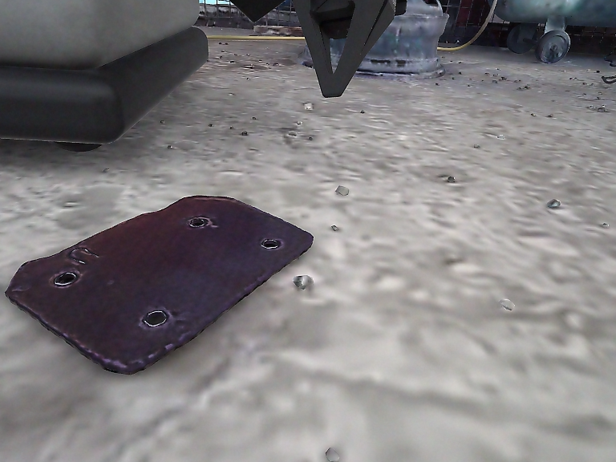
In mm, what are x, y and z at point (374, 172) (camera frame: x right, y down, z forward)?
(85, -76, 536)

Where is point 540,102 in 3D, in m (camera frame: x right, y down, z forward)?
(0.536, -0.297, 0.957)

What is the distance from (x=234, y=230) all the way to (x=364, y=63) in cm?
85.0

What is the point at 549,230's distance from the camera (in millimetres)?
432

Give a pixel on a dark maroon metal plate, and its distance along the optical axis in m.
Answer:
(87, 310), 0.275 m

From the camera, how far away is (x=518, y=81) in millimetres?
1151

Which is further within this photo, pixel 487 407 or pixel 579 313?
pixel 579 313

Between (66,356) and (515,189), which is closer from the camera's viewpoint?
(66,356)

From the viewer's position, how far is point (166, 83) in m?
0.547

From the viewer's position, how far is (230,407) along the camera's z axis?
0.232 meters

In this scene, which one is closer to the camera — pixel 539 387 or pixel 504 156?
pixel 539 387

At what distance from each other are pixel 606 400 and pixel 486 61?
4.868 feet

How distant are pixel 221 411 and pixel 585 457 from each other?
0.196m

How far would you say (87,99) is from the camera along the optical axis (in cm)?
38.5

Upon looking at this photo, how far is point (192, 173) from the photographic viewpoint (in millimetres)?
495

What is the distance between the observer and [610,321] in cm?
31.5

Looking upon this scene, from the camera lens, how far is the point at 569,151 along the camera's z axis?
2.173 feet

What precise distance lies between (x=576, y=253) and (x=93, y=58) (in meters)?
0.494

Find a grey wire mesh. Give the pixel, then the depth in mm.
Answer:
(451,20), 1848 mm

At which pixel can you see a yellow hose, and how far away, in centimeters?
(273,37), 156.9 centimeters
